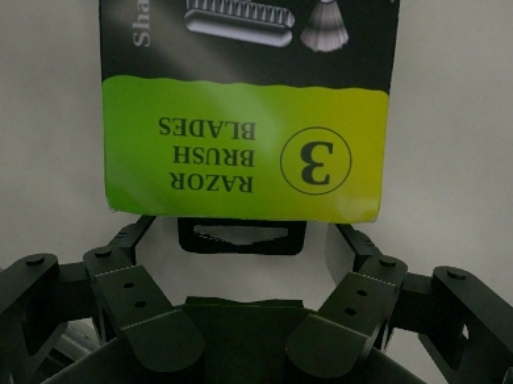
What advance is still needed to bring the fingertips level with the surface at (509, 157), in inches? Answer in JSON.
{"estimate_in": 1.1}
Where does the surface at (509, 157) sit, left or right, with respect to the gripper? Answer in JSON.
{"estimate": "right"}
